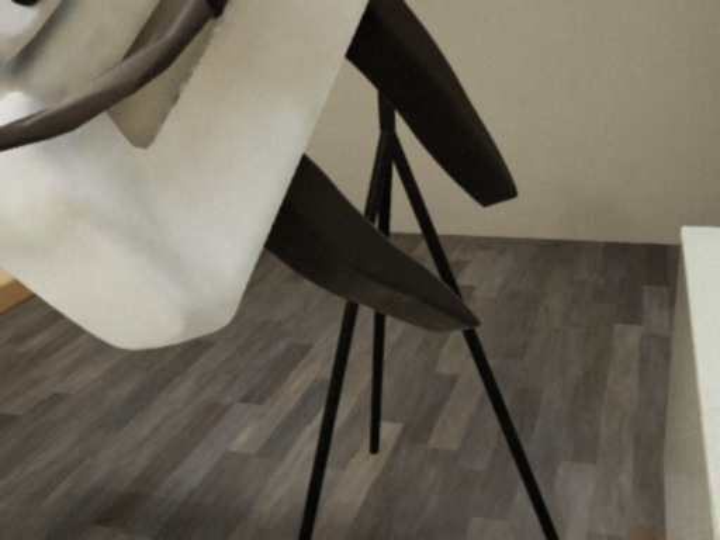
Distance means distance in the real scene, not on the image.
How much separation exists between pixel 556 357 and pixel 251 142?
6.311 ft

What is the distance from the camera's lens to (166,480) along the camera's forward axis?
167.3 cm

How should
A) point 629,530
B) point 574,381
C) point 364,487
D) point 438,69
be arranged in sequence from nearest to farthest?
point 438,69 → point 629,530 → point 364,487 → point 574,381

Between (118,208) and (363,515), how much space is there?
1430mm

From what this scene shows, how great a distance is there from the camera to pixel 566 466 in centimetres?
163.5

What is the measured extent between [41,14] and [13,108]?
19mm

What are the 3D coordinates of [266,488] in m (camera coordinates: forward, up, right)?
(1.626, -0.421, -0.180)

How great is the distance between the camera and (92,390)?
6.710 ft

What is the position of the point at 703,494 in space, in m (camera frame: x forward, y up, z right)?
(0.223, -0.059, 0.091)

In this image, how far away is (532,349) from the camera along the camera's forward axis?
2.105 metres

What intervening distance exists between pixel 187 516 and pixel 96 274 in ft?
4.821

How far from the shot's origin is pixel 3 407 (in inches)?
78.47

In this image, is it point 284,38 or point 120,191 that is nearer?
point 120,191

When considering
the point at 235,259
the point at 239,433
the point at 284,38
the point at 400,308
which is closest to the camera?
the point at 235,259

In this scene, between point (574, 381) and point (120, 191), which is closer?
point (120, 191)

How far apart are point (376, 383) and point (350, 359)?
0.543m

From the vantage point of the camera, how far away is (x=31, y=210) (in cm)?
17.7

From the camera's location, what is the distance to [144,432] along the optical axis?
1.847 m

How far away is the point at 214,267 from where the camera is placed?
19.8 cm

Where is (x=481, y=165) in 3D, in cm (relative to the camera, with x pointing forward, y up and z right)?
(31.5, 3.9, 4.5)

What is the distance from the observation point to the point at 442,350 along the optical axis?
212.8 centimetres

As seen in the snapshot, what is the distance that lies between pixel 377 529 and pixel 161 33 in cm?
143.1
